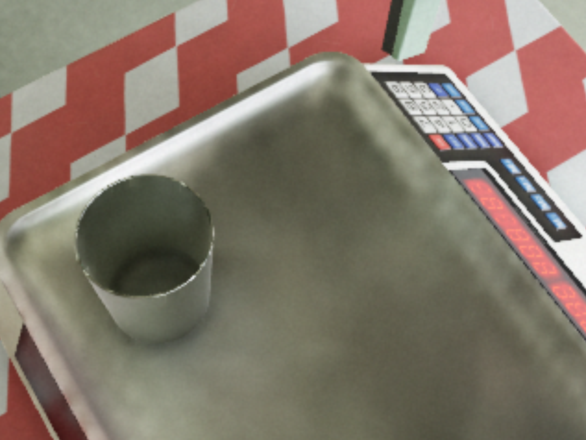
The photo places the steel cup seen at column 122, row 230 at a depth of 0.61 meters.
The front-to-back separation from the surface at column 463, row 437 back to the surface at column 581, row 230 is 0.14 meters.
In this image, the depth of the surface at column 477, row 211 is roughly 0.64 meters.
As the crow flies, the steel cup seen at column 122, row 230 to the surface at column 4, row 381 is 0.17 meters.
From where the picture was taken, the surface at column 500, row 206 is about 0.69 meters away.
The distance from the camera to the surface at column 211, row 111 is 0.67 meters.
